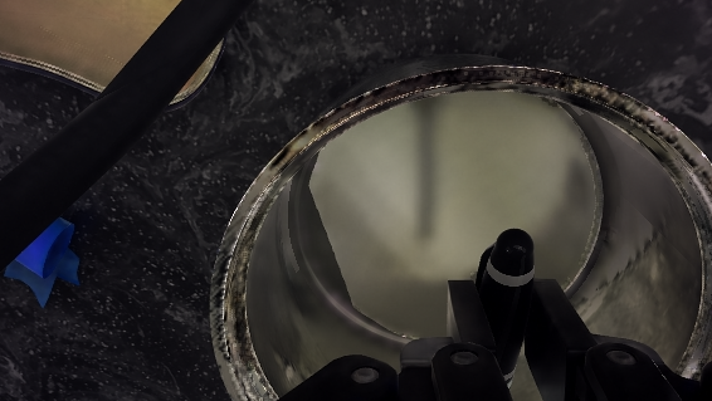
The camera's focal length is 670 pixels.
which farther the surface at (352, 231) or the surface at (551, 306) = the surface at (352, 231)
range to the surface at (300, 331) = 0.300 m
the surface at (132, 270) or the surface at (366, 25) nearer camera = the surface at (366, 25)
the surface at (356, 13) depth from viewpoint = 0.286 m
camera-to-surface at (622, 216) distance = 0.302 m
